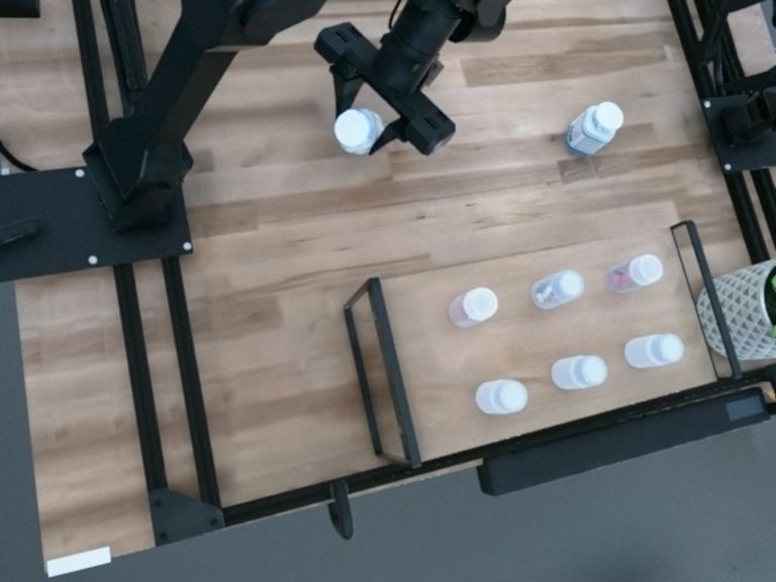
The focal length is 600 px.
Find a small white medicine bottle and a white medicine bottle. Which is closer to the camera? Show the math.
Small white medicine bottle: pixel (559, 376), depth ~ 65.1 cm
White medicine bottle: pixel (581, 131), depth ~ 86.5 cm
Compare the depths: 65.1 < 86.5
Closer: small white medicine bottle
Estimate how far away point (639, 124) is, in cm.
95.2
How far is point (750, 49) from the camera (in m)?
1.040
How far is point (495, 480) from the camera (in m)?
0.770
